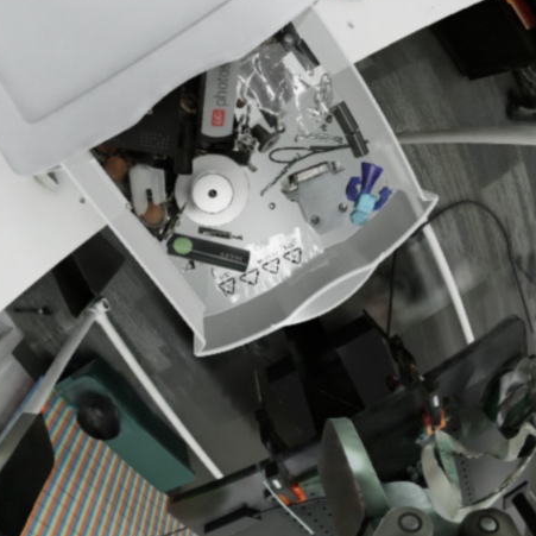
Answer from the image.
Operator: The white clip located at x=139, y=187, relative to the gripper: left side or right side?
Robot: Left.
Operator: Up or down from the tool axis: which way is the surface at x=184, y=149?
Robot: Up.
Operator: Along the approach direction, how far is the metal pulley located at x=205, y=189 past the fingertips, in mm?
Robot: 114 millimetres.
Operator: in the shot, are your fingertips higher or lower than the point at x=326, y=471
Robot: Higher.
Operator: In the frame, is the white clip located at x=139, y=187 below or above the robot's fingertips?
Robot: Above.
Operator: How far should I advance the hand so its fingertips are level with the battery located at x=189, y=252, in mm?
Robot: 119 millimetres.
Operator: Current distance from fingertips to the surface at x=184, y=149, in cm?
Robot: 14.5 centimetres.
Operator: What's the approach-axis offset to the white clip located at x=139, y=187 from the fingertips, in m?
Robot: 0.112 metres.
